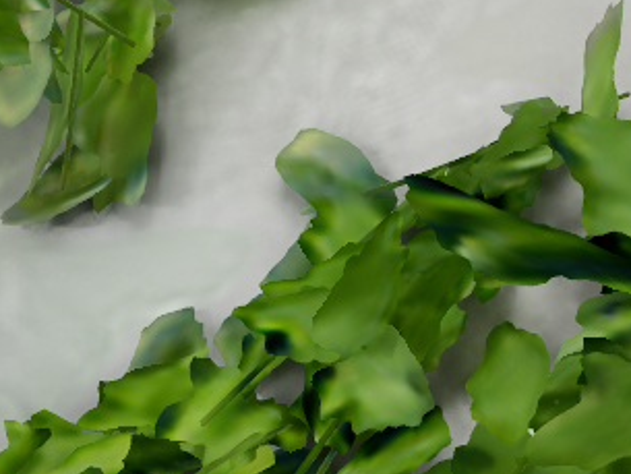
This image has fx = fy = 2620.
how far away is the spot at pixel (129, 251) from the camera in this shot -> Maybe 42.3 cm.
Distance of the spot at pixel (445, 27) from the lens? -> About 43.4 cm.
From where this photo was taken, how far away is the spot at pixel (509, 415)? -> I'd say 34.4 cm.
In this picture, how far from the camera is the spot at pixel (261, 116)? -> It's about 43.0 cm away.
